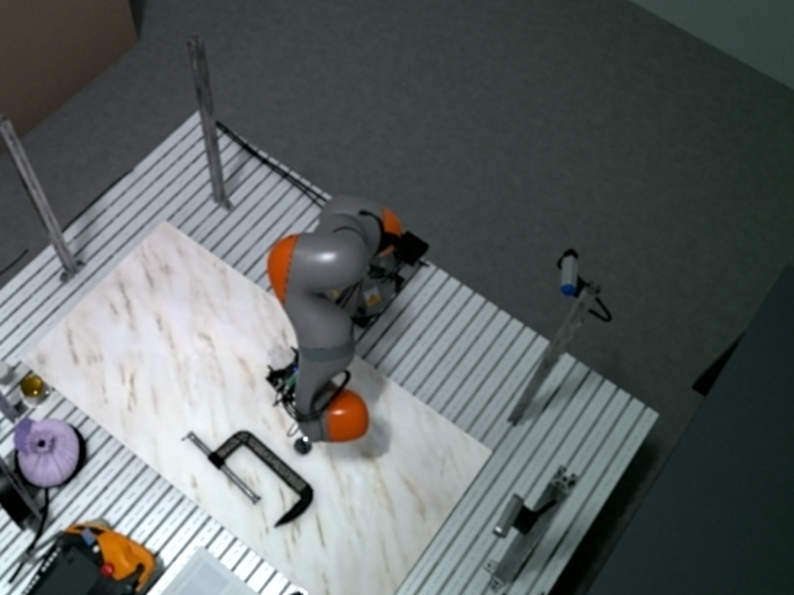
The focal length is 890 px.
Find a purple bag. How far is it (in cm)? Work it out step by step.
Position in the image: (39, 468)
Edges: (45, 419), (45, 487)
Span in pixels = 487 − 419 = 68 px
Real span ≈ 17.8 cm
Depth = focal length × real span ÷ span in pixels = 890 × 17.8 ÷ 68 = 233.0 cm
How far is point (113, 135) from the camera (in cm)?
385.1
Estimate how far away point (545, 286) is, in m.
3.531
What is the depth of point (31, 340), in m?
2.569
